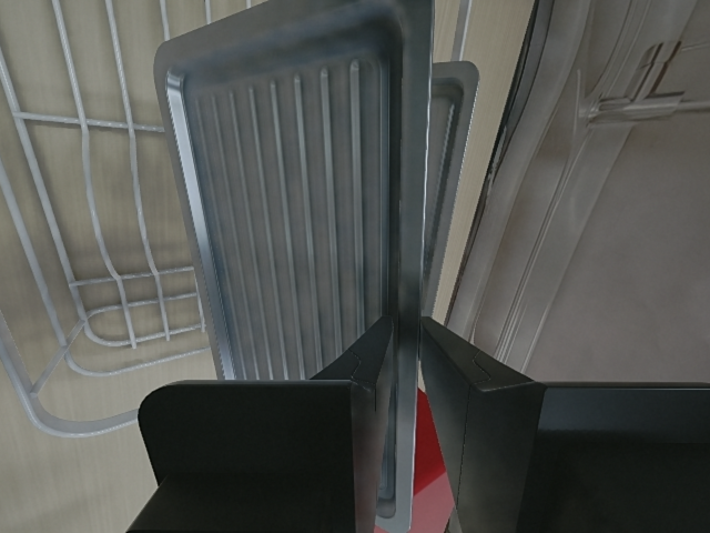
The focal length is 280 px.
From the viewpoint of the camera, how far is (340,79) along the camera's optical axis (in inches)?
3.77

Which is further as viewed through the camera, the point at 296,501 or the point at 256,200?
the point at 256,200

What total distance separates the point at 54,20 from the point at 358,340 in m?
0.283

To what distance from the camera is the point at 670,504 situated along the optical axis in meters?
0.028

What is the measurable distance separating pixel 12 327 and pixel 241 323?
0.205 m

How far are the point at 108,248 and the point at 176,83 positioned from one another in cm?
17.6

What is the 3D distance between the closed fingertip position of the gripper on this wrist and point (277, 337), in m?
0.074

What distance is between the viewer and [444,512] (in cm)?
37.1

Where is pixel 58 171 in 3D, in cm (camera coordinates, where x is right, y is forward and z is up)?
(-20.7, 22.5, 6.7)

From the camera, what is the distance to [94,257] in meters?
0.252

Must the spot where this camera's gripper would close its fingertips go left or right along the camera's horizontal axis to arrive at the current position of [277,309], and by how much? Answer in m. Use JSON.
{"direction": "left", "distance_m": 0.057}

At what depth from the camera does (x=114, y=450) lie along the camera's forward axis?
0.316 meters

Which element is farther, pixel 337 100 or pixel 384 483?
pixel 384 483

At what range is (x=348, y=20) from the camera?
0.288ft

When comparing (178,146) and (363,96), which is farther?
(178,146)

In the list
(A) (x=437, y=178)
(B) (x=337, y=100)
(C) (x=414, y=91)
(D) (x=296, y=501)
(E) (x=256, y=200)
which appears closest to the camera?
(D) (x=296, y=501)

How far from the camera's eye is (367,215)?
0.105 m

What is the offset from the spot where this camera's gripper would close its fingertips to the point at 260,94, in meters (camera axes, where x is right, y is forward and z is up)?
(-0.056, 0.008, 0.093)

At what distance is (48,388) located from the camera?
0.882ft

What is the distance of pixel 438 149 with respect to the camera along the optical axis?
0.683 feet

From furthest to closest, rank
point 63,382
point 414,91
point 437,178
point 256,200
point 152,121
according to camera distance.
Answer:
1. point 63,382
2. point 152,121
3. point 437,178
4. point 256,200
5. point 414,91

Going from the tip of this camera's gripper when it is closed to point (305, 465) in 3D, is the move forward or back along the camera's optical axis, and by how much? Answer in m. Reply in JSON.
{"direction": "back", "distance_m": 0.069}

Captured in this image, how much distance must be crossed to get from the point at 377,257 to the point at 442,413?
0.055m

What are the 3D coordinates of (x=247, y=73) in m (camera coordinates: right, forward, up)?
(-0.041, 0.118, 0.077)

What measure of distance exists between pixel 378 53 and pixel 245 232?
0.097 m

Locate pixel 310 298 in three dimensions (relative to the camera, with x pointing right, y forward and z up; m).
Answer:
(-0.019, 0.132, -0.014)

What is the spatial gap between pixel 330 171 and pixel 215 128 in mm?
66
